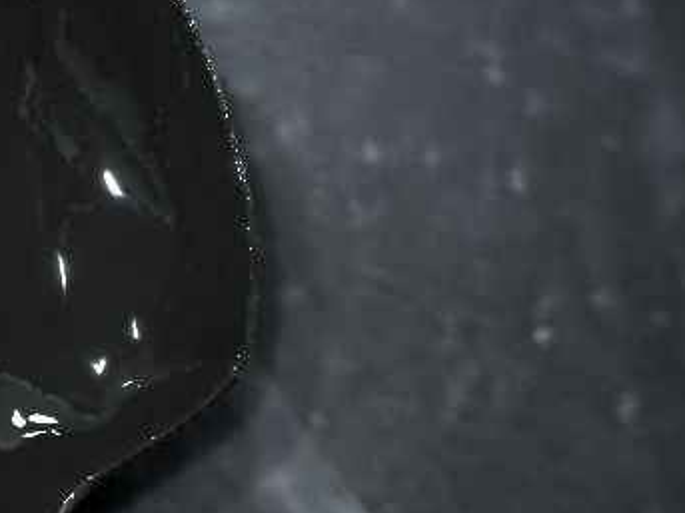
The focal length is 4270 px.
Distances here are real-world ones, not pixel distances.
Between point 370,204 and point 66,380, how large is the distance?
0.153 feet

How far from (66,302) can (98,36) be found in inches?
1.23

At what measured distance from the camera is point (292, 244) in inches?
20.14

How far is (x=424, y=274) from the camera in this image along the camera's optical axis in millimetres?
512

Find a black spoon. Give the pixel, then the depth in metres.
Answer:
[48, 112], 0.501 metres

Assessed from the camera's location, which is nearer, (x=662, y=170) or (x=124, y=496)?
(x=124, y=496)

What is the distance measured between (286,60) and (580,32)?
38 mm

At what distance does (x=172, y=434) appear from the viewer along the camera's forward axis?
480 millimetres

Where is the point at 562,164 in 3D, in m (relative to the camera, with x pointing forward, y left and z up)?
(0.523, -0.027, 0.011)

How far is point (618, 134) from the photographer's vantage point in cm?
52.7

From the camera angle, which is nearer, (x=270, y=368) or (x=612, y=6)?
(x=270, y=368)

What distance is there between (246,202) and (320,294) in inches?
0.95

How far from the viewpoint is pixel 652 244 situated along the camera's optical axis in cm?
51.8

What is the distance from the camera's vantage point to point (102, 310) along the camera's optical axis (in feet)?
1.629

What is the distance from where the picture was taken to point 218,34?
52.8 centimetres

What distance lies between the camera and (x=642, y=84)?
0.531m

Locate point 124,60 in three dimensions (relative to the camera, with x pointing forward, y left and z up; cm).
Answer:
(49.8, 2.5, 2.3)
